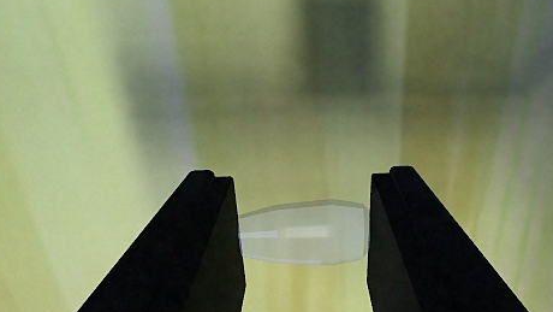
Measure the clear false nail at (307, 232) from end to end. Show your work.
True span ≈ 2.2 cm
Endpoints: (238, 232), (369, 232)
Apparent span = 369 - 238 = 131 px
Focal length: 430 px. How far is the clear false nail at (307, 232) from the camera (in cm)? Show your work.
Distance = focal length × true span / apparent span = 430 × 2.2 / 131 = 7.2 cm
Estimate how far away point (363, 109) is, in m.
0.161
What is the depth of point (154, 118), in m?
0.160
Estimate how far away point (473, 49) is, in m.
0.153
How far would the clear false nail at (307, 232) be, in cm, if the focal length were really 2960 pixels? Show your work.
Distance = focal length × true span / apparent span = 2960 × 2.2 / 131 = 49.7 cm
